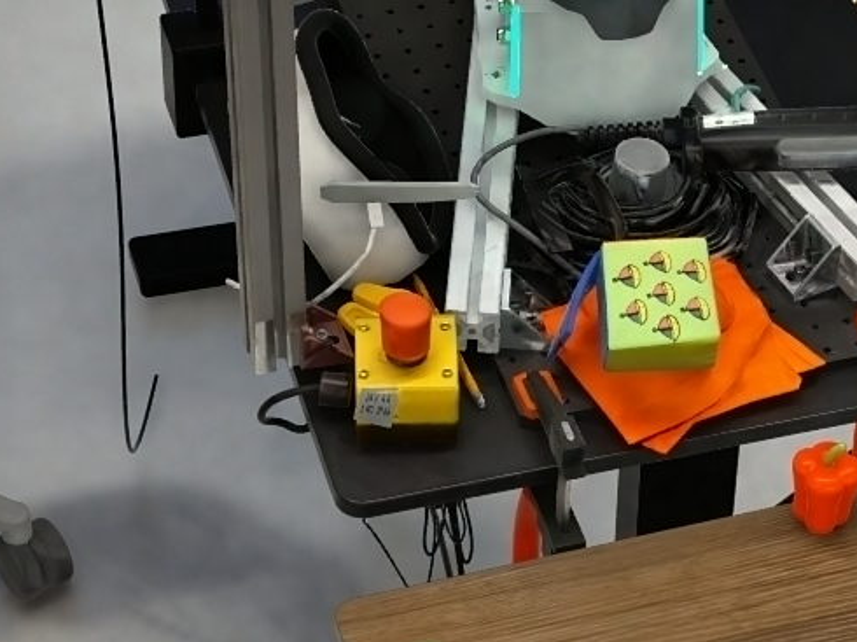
please estimate depth for the yellow emergency stop box @ [406, 403]
Report lengths in m. Digits only.
2.47
How long is the yellow emergency stop box @ [406, 403] (m)? Digits only.
0.11
Please determine how far apart the yellow emergency stop box @ [406, 403] and the bell pepper @ [815, 504] are. Report lengths in m. Digits only.
0.30
Could you tell me the width of the yellow emergency stop box @ [406, 403] (m)? Digits only.
0.07
